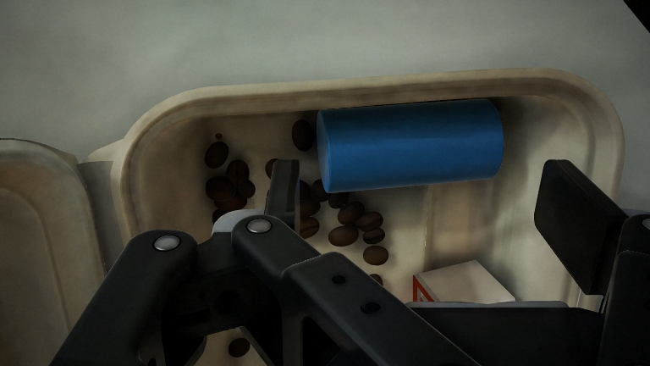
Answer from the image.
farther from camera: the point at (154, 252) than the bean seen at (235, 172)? No.
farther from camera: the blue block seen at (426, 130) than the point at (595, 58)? No.
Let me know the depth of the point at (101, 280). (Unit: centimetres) I'd estimate 16.2 cm.
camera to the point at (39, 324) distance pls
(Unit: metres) 0.169 m.
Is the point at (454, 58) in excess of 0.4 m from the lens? No.
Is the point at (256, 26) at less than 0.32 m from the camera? Yes.
